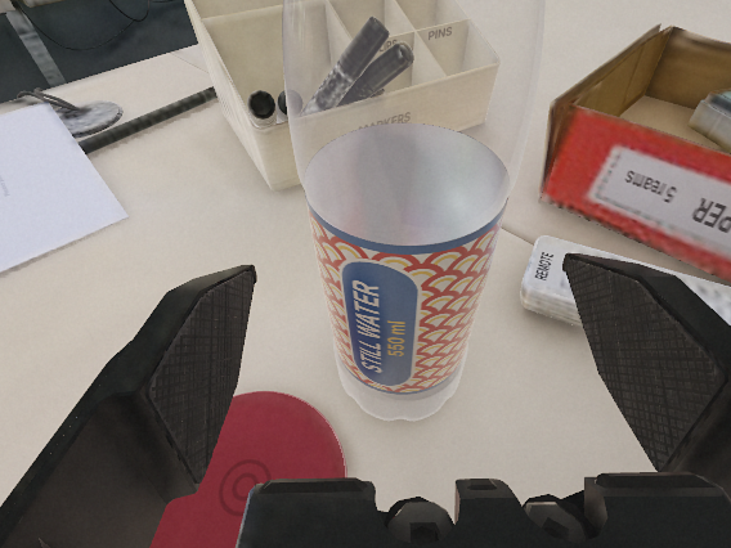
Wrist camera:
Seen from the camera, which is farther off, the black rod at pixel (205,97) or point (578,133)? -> the black rod at pixel (205,97)
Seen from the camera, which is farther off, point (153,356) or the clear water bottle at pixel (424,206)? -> the clear water bottle at pixel (424,206)
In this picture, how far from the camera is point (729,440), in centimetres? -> That's 6.0 centimetres.
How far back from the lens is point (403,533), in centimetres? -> It's roughly 2.7 centimetres from the lens.
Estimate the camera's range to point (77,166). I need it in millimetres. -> Approximately 334 millimetres.
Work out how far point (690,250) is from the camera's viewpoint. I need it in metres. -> Around 0.246 metres.
